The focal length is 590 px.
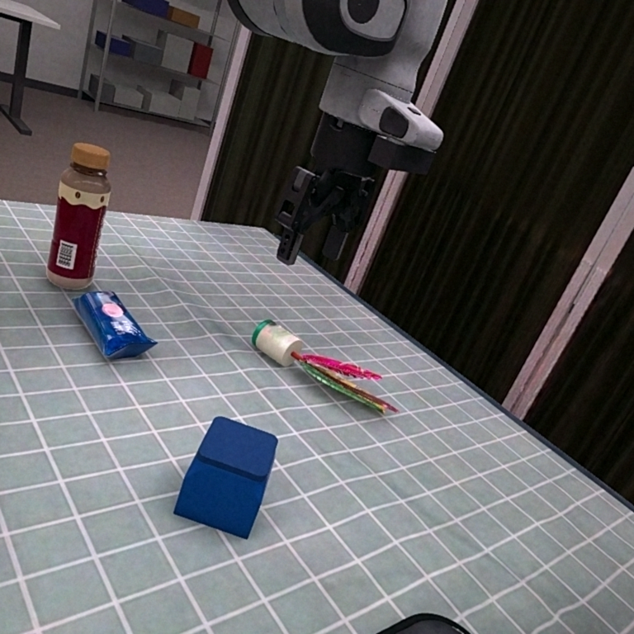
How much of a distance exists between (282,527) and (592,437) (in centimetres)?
81.0

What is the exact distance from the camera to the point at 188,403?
591 millimetres

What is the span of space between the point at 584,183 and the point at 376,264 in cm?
46.6

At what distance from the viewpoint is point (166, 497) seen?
1.541 ft

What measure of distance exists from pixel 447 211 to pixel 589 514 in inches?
28.77

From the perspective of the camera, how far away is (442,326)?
1268mm

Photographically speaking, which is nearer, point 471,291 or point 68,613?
point 68,613

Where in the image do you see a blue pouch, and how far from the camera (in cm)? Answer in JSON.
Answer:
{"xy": [100, 311], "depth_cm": 63.3}

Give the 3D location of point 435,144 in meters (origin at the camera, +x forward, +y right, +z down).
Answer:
(0.592, 0.120, -0.175)

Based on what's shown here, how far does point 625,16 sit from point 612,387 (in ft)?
2.087

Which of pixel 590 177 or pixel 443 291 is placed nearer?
pixel 590 177

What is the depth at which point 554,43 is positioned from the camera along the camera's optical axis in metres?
1.067

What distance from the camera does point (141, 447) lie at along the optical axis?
0.512 metres

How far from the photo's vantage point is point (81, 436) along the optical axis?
19.67 inches

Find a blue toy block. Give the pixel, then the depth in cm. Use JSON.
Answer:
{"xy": [227, 462], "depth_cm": 43.8}

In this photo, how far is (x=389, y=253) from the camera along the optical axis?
1334 millimetres

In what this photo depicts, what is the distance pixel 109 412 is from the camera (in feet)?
1.769

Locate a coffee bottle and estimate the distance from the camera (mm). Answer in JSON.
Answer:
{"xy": [85, 228], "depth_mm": 685}

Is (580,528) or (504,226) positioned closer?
(580,528)

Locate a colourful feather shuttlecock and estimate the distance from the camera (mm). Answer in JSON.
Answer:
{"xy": [286, 343], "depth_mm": 706}

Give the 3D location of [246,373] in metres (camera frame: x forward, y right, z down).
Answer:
(0.676, -0.082, 0.065)
